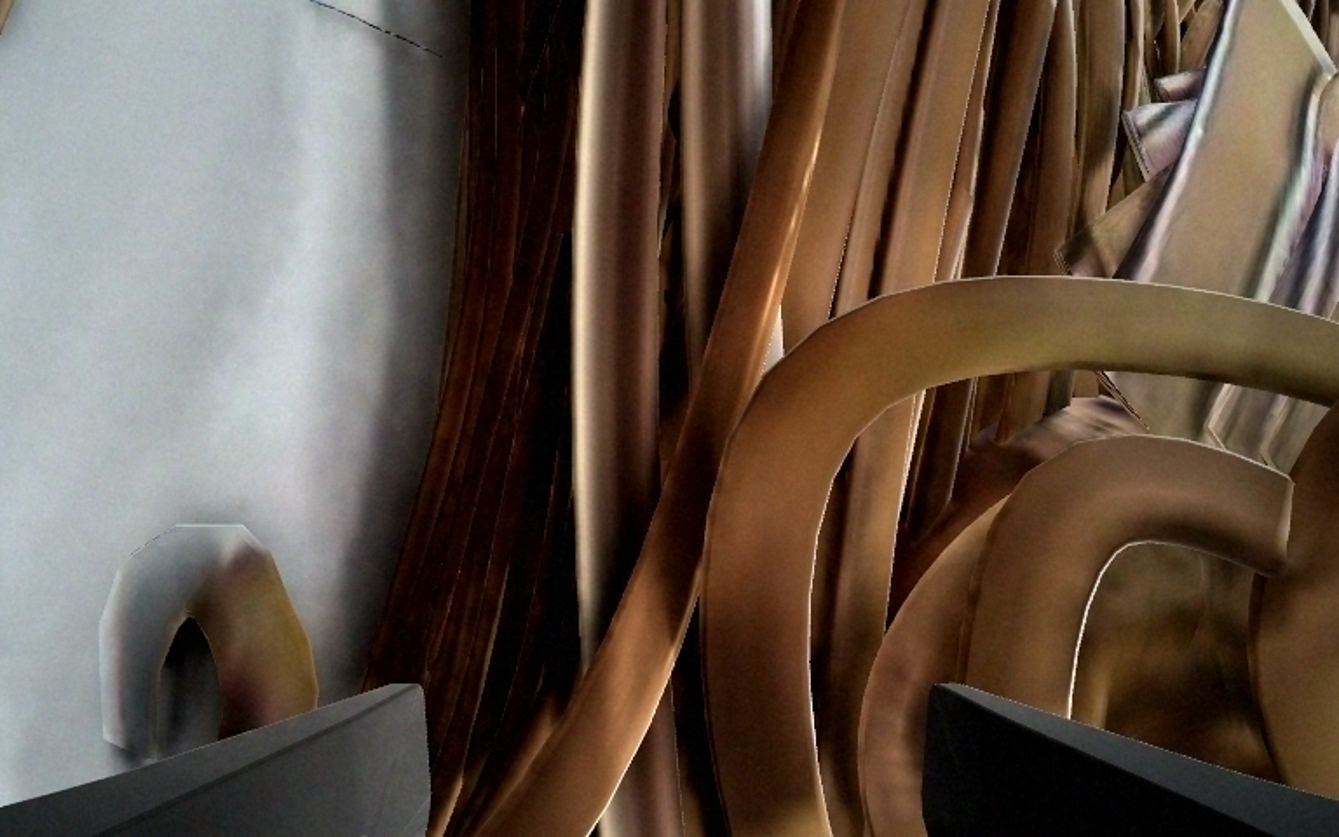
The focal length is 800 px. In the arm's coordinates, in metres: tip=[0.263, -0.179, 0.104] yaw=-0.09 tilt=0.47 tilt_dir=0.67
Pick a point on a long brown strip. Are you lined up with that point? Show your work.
Long brown strip: pixel (668, 585)
Going straight down, the gripper lands at: (507, 610)
Offset right in the picture ≈ 0.023 m
Offset up in the picture ≈ 0.008 m
Picture right, in the arm's axes = (cos(yaw), sin(yaw)) = (cos(-0.09), sin(-0.09)) = (0.996, -0.090)
Picture up, in the arm's axes = (-sin(yaw), cos(yaw)) = (0.090, 0.996)
Move = offset right · picture right + offset up · picture up = 0.023 · (0.996, -0.090) + 0.008 · (0.090, 0.996) = (0.024, 0.006) m
Goal = tip + move = (0.263, -0.179) + (0.024, 0.006) = (0.287, -0.173) m
Distance to move = √(0.024² + 0.006²) = 0.025 m
Lined up (within 0.02 m)? 0.025 ≥ 0.02, so no
